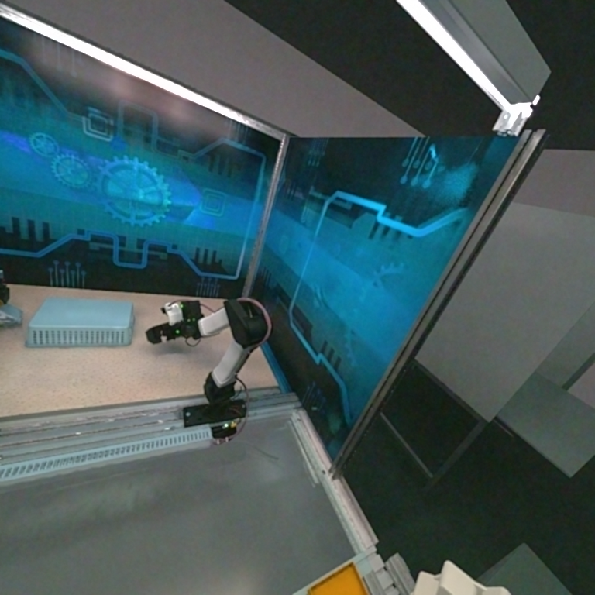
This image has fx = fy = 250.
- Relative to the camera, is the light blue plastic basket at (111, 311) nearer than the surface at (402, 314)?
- no
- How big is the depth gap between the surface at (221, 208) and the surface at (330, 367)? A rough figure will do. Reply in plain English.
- 17 inches.
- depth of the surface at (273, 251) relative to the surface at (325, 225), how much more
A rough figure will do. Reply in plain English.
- Approximately 15 inches.
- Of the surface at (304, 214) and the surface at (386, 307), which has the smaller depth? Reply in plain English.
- The nearer one is the surface at (386, 307).
